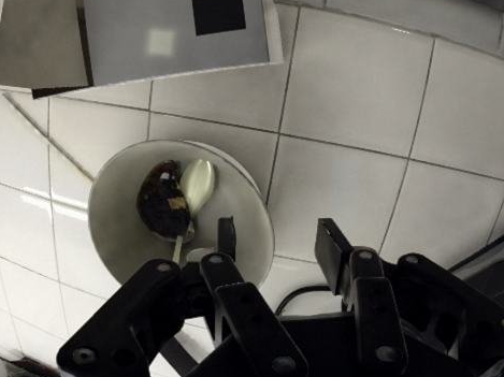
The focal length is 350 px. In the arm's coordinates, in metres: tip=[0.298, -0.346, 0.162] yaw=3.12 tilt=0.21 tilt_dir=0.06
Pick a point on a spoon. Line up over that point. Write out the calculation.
Spoon: pixel (197, 177)
Spot straight below the gripper: (283, 164)
Gap right in the picture ≈ -0.071 m
Gap up in the picture ≈ -0.016 m
Picture right, in the arm's axes = (cos(yaw), sin(yaw)) = (cos(3.12), sin(3.12)) = (-1.000, 0.022)
Picture up, in the arm's axes = (-sin(yaw), cos(yaw)) = (-0.022, -1.000)
Move = gap right × picture right + gap up × picture up = -0.071 × (-1.000, 0.022) + (-0.016) × (-0.022, -1.000) = (0.071, 0.014) m
Goal = tip + move = (0.298, -0.346) + (0.071, 0.014) = (0.369, -0.332) m
Length of the move = √(0.071² + 0.014²) = 0.072 m
Lined up before the move (within 0.02 m)? 0.072 ≥ 0.02, so no
